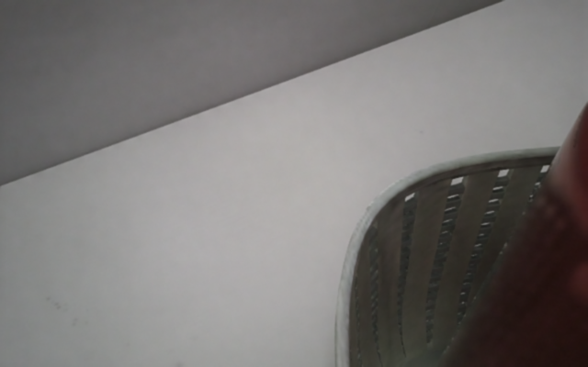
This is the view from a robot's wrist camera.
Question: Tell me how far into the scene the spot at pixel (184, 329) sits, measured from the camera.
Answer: 23.3cm.

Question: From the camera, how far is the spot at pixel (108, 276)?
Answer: 24.4cm.

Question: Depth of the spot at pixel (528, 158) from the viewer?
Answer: 16.1cm.

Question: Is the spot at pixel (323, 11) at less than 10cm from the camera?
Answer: No.

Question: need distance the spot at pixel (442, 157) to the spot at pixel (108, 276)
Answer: 13.8cm.

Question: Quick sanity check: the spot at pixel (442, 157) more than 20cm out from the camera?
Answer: Yes.

